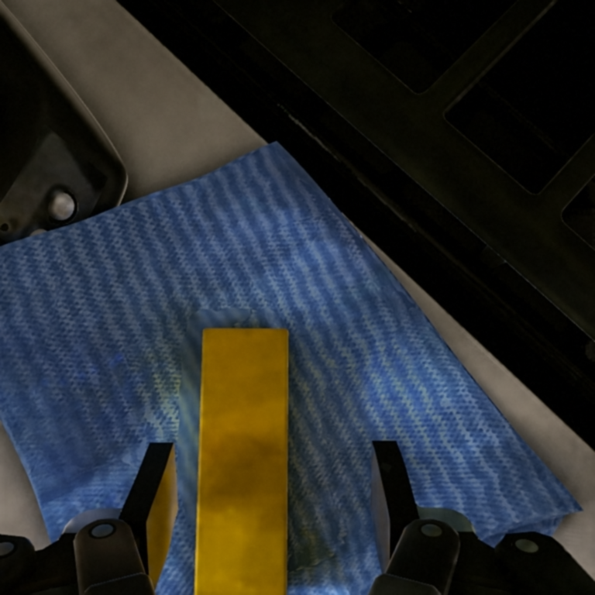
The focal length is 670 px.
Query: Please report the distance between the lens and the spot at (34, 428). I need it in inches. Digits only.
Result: 8.2
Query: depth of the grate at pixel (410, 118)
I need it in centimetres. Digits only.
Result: 21.5
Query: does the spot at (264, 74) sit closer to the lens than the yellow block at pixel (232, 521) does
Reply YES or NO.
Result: NO
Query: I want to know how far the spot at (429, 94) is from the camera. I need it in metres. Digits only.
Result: 0.218
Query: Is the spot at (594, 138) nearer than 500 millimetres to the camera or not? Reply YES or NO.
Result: YES
